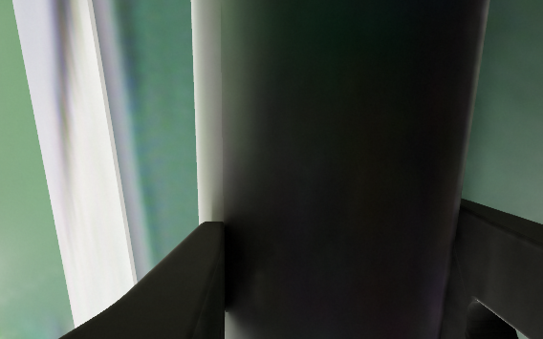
Along the camera's viewing axis, point (475, 180) is 12.0 cm out.
Of the pair point (473, 158) and point (390, 89), the one farther out is point (473, 158).
The depth of point (78, 79) is 16.7 cm.
